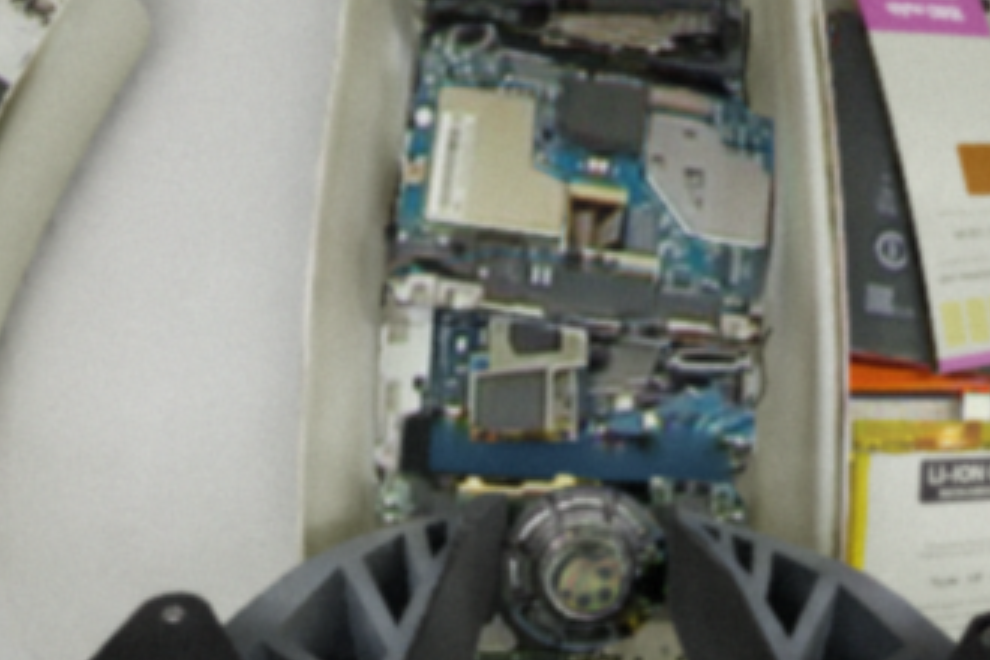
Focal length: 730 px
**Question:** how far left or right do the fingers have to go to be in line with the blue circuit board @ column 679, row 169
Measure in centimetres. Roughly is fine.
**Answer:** right by 2 centimetres

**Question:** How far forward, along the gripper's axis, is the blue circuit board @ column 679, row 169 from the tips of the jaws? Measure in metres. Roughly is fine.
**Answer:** 0.03 metres

